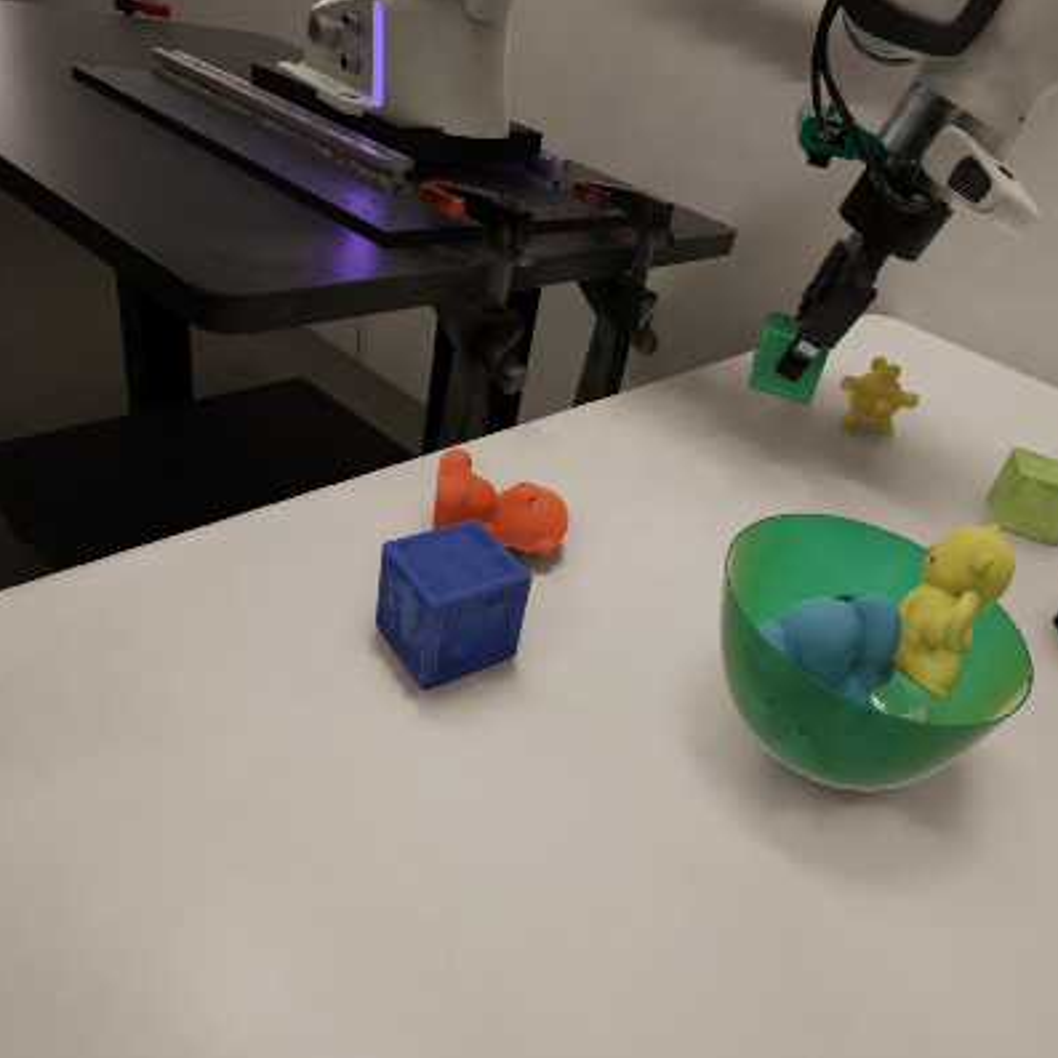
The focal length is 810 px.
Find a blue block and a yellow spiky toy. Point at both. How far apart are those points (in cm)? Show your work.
Blue block: pixel (435, 582), depth ≈ 37.7 cm
Yellow spiky toy: pixel (875, 401), depth ≈ 75.9 cm
Gap across the image ≈ 34.5 cm
Depth gap = 75.9 - 37.7 = 38.2 cm
Straight-line distance = √(gap across the image² + depth gap²) = √(34.5² + 38.2²) = 51.5 cm
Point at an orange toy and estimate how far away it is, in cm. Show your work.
Position in the image: (457, 486)
Edge pixels: (437, 487), (570, 517)
Apparent span = √((570 - 437)² + (517 - 487)²) = 136 px
True span ≈ 8.3 cm
Depth = focal length · true span / apparent span = 810 · 8.3 / 136 = 49.4 cm
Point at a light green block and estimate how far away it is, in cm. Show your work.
Position in the image: (1027, 481)
Edge pixels: (1017, 535), (1055, 460)
Apparent span = √((1055 - 1017)² + (535 - 460)²) = 84 px
True span ≈ 7.2 cm
Depth = focal length · true span / apparent span = 810 · 7.2 / 84 = 69.4 cm
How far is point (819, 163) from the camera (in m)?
0.59
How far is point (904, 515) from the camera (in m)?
0.66
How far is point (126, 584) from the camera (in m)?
0.40
